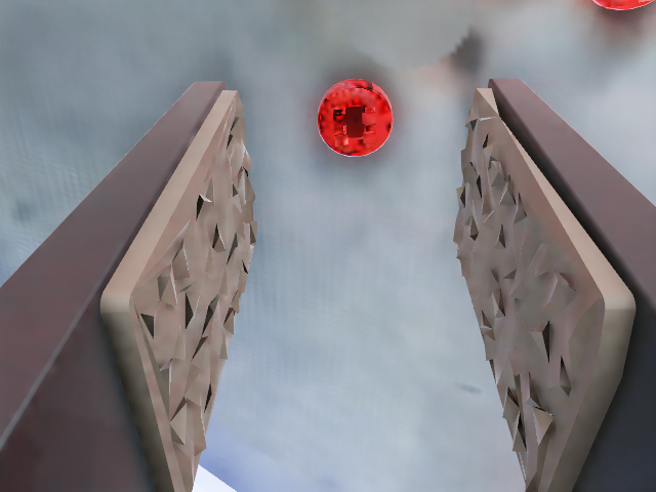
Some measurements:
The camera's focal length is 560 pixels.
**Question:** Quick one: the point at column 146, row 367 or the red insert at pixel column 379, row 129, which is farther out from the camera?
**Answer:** red insert at pixel column 379, row 129

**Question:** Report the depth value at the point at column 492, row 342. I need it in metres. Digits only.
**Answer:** 0.062

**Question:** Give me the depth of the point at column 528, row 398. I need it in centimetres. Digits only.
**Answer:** 4.8

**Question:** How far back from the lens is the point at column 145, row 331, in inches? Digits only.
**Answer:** 1.6

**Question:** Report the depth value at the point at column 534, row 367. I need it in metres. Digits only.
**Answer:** 0.049

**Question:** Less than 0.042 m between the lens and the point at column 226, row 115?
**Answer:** no

